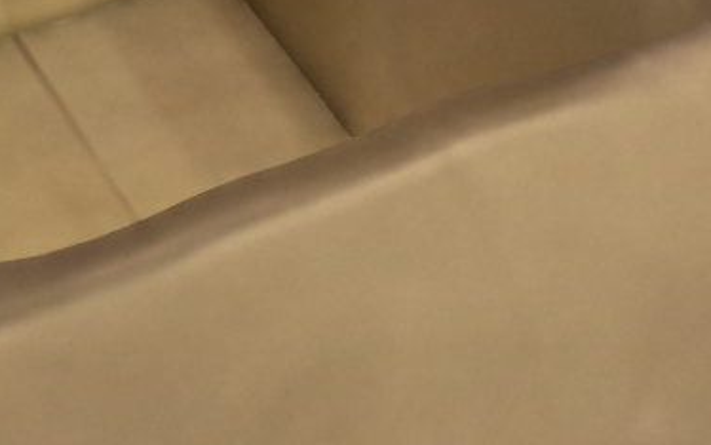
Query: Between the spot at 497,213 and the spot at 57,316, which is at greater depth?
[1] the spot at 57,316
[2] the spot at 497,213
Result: 2
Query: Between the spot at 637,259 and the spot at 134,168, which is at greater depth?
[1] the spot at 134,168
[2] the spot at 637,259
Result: 1
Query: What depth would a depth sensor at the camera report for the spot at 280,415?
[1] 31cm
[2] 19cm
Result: 1
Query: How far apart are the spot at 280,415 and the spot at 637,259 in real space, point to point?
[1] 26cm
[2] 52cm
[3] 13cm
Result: 3
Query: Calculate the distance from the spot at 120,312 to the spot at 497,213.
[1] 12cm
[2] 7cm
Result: 1
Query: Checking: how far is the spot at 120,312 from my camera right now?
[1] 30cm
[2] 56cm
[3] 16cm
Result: 1
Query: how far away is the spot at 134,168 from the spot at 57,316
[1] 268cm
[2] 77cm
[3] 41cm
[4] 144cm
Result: 3
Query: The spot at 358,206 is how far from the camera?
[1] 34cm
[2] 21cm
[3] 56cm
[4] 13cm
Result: 1
